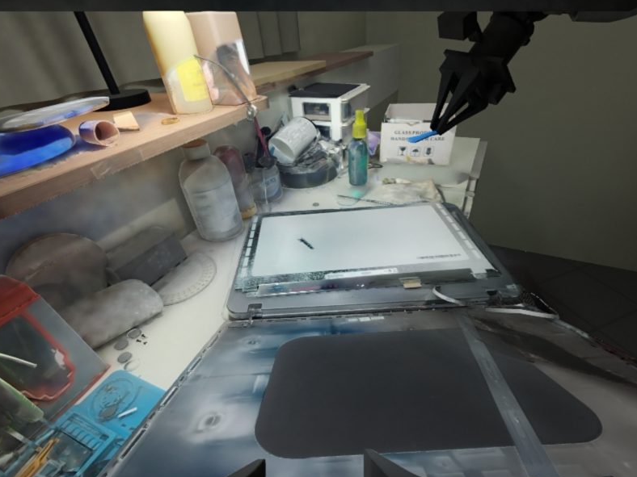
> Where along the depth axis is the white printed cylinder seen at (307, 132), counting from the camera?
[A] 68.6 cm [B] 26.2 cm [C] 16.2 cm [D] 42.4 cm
[A] 68.6 cm
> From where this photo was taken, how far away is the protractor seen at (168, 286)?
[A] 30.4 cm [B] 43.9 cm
[B] 43.9 cm
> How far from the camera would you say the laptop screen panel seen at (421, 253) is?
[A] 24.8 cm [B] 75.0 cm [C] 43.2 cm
[C] 43.2 cm
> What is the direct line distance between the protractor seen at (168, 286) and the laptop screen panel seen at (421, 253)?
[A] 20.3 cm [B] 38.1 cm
[B] 38.1 cm
